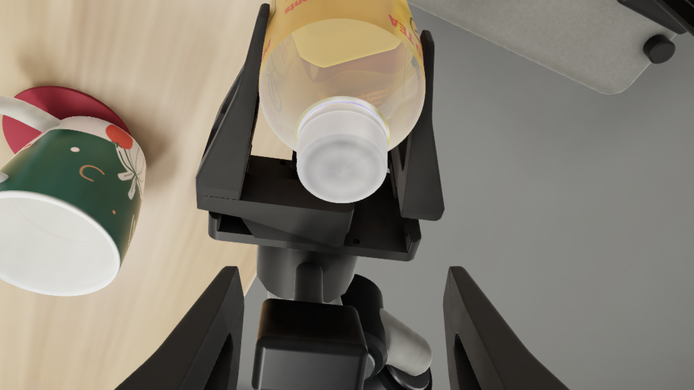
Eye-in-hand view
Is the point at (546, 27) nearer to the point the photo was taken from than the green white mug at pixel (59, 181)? nope
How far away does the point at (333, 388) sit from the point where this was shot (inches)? 7.9 inches
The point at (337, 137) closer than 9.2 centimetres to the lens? nope
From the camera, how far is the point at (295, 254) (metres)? 0.271 metres
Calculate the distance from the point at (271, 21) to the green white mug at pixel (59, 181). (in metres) 0.169 metres
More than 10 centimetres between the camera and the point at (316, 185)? yep
